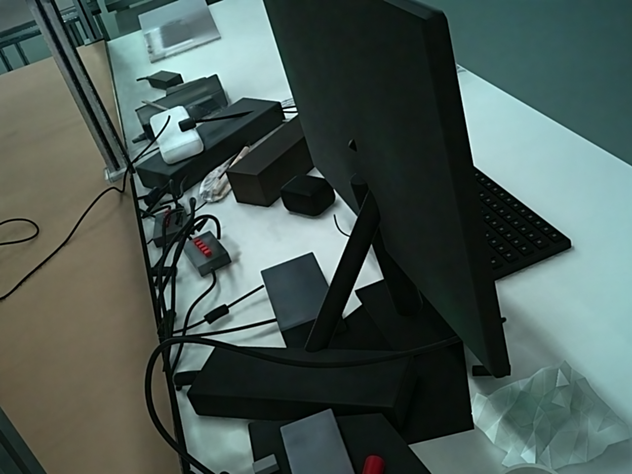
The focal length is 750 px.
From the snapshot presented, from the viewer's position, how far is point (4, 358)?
1.10 metres

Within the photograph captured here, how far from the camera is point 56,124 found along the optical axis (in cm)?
193.3

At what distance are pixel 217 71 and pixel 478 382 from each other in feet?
4.46

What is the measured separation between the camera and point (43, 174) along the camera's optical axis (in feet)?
5.47

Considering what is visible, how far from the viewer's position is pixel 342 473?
691 millimetres

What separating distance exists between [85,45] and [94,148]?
38.75 inches

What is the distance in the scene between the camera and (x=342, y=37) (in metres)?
0.69

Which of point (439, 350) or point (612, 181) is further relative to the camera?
point (612, 181)

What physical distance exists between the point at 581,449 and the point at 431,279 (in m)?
0.21

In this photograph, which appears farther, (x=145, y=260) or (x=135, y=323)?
(x=145, y=260)

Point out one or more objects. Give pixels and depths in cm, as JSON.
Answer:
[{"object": "grey flat panel", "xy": [170, 21], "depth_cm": 252.1}, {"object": "black rounded box", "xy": [308, 202], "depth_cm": 118.8}]

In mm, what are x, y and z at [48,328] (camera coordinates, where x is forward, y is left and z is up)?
(1133, 402, -138)

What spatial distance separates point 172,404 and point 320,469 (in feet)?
0.91

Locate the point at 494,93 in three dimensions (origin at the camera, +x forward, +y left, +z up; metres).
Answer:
(1.410, -0.334, 0.268)

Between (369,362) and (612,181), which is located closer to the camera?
(369,362)

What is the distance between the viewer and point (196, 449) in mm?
854

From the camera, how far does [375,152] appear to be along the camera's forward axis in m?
0.75

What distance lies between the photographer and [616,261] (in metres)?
0.93
